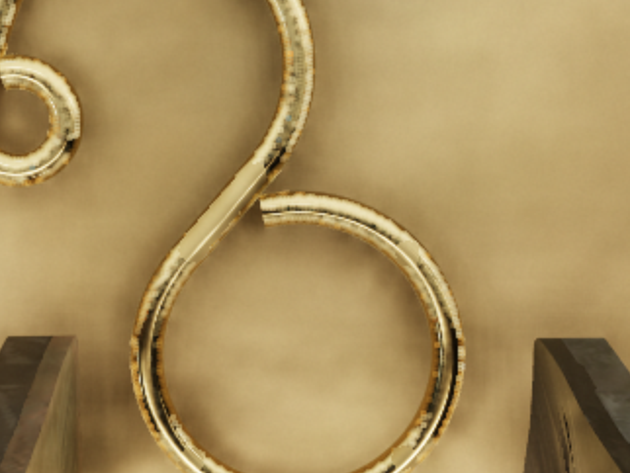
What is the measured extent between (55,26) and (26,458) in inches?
1.98

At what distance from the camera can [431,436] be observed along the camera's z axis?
13.6cm

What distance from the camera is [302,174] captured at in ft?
0.440

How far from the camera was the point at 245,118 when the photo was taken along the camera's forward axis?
0.436 ft

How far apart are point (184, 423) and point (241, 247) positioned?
0.021 metres

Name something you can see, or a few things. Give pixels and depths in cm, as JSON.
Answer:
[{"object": "gold hook", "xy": [302, 69], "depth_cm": 12.9}]

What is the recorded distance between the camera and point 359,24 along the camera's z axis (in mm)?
132

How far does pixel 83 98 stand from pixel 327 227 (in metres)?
0.030

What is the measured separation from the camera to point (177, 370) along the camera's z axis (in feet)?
0.449

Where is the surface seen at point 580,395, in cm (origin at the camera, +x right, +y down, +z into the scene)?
(2.4, 1.5, 11.6)

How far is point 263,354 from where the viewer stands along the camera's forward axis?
0.137 meters

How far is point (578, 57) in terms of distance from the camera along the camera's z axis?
134 millimetres

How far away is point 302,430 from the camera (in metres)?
0.139

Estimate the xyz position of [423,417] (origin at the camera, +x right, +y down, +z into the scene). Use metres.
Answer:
(0.012, 0.020, 0.136)
